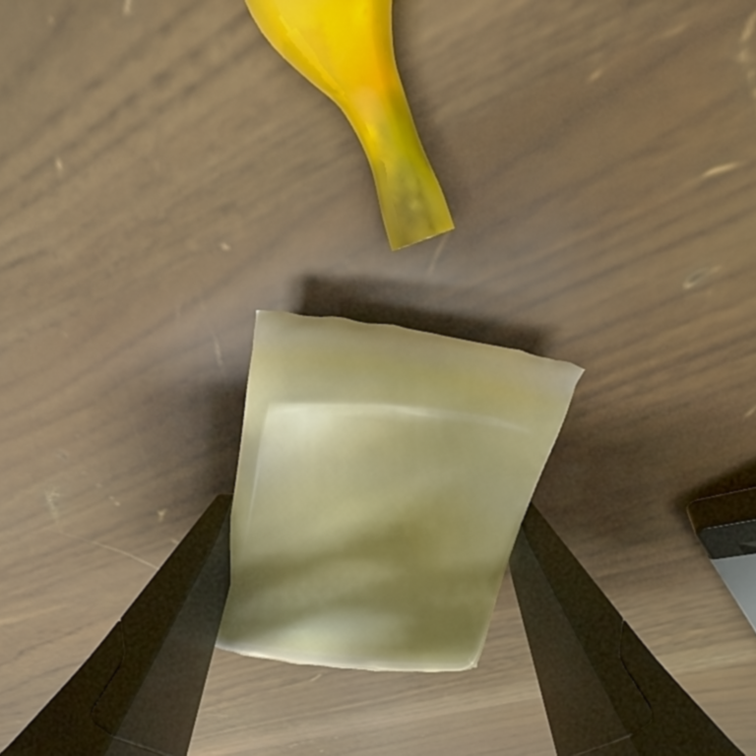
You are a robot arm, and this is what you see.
Q: Are my fingertips within 19 cm of the yellow banana?
A: yes
